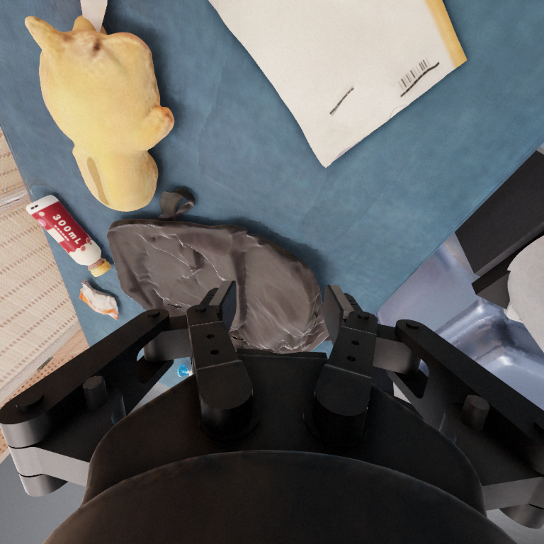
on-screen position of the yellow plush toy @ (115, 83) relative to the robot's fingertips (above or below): Above.
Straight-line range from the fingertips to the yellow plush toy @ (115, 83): 28.4 centimeters.
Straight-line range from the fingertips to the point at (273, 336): 35.1 centimeters.
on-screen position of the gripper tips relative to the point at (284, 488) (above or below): Above.
